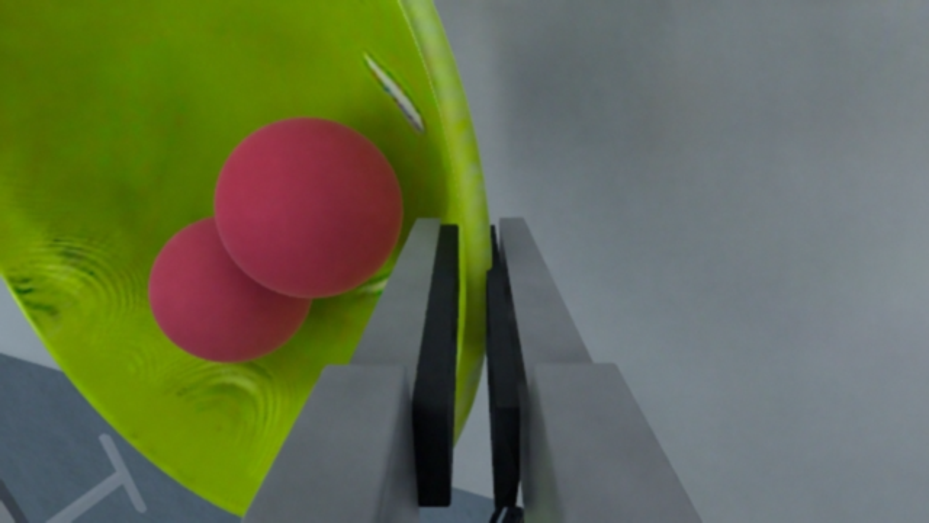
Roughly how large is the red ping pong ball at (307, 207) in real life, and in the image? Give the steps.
Physical span ≈ 3.7 cm
Edge pixels: (214, 207), (403, 207)
Apparent span = 403 - 214 = 189 px
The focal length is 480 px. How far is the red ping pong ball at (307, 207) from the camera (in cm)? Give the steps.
Depth = focal length · physical span / apparent span = 480 · 3.7 / 189 = 9.4 cm
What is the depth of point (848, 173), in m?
0.18
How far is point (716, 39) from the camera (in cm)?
17.9
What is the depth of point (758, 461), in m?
0.24
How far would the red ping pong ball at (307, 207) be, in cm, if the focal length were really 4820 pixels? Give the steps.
Depth = focal length · physical span / apparent span = 4820 · 3.7 / 189 = 94.4 cm
